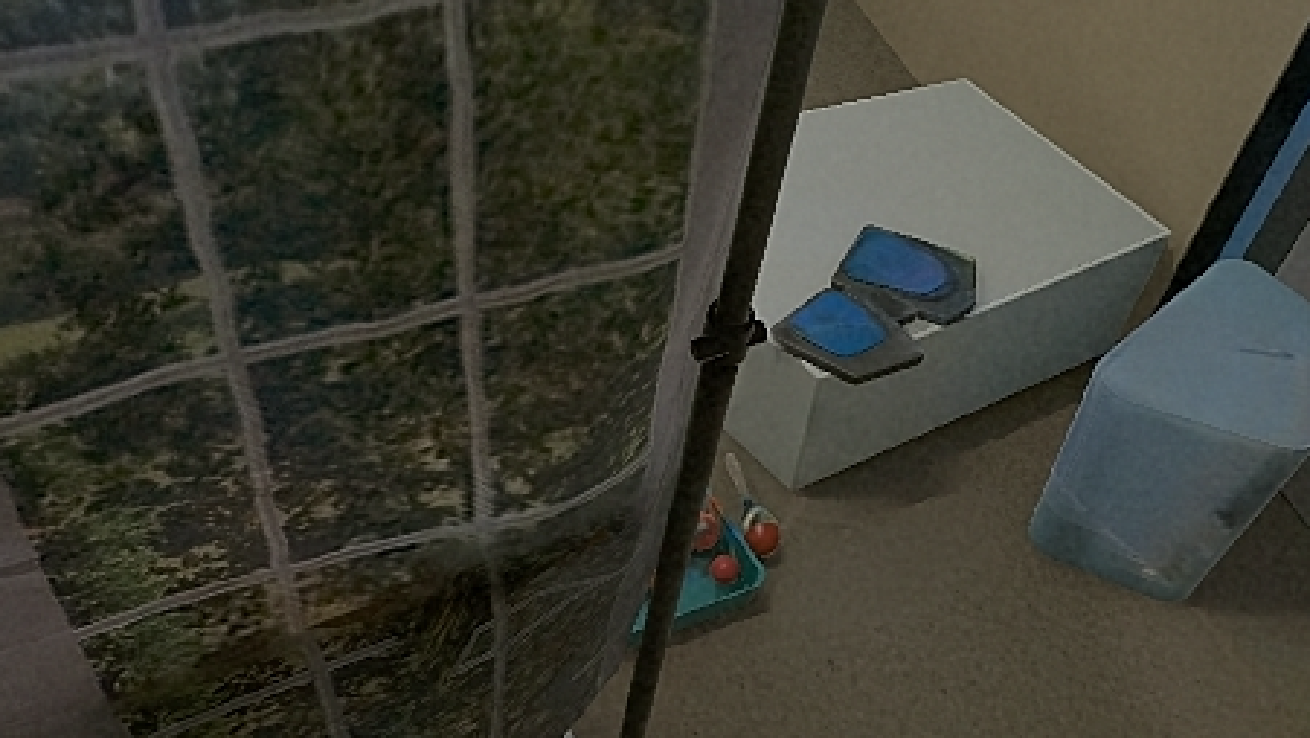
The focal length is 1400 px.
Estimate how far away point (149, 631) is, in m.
0.897
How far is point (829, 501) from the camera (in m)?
2.105
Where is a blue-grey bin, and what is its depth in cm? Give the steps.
Position in the image: (1174, 454)
Edge pixels: (1069, 565), (1300, 296)
Apparent size = sqrt((1300 - 1069)**2 + (565 - 296)**2) = 355 px
Real size ~ 48.9 cm
Depth = focal length * real size / apparent size = 1400 * 48.9 / 355 = 192.8 cm
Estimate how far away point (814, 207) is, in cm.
204.9
